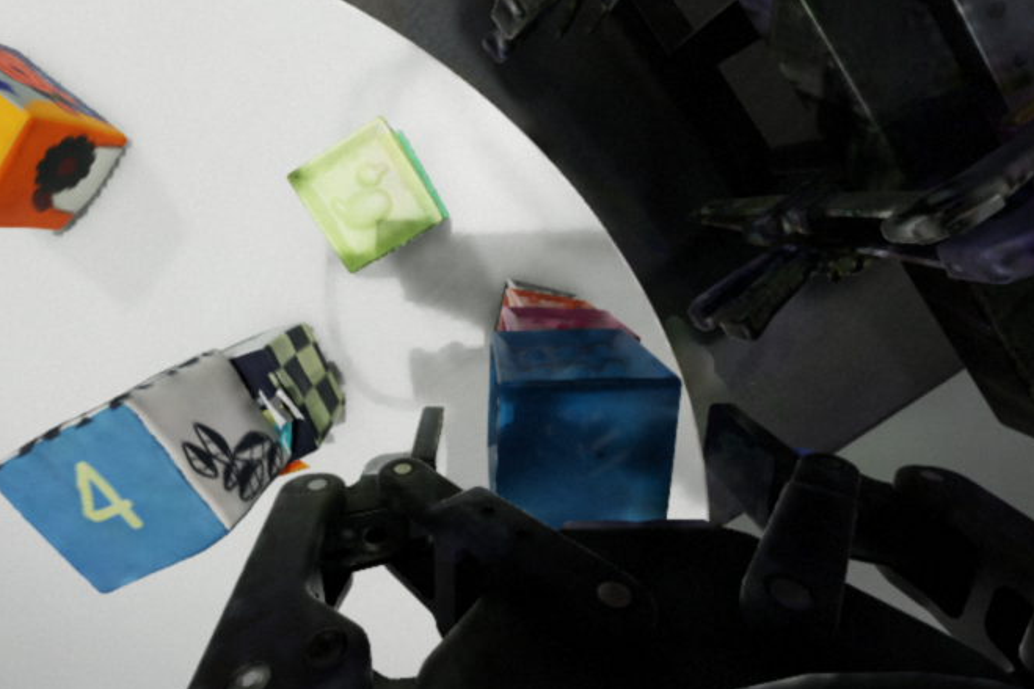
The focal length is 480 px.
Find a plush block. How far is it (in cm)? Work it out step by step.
Pixel: (141, 488)
Edges: (113, 398), (195, 555)
Size in pixels = sqrt((195 - 113)^2 + (555 - 398)^2) = 177 px
Real size ≈ 7.9 cm
Depth = focal length * real size / size in pixels = 480 * 7.9 / 177 = 21.4 cm
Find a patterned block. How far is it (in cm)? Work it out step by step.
Pixel: (295, 363)
Edges: (263, 331), (317, 450)
Size in pixels = sqrt((317 - 263)^2 + (450 - 331)^2) = 131 px
Real size ≈ 8.4 cm
Depth = focal length * real size / size in pixels = 480 * 8.4 / 131 = 30.8 cm
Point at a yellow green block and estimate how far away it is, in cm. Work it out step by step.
Pixel: (353, 204)
Edges: (318, 226), (414, 166)
Size in pixels = sqrt((414 - 318)^2 + (226 - 166)^2) = 113 px
Real size ≈ 5.4 cm
Depth = focal length * real size / size in pixels = 480 * 5.4 / 113 = 22.9 cm
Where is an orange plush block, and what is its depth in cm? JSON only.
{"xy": [2, 132], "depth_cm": 24.6}
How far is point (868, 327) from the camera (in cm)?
108.7
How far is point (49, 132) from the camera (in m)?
0.26
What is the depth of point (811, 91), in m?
0.26
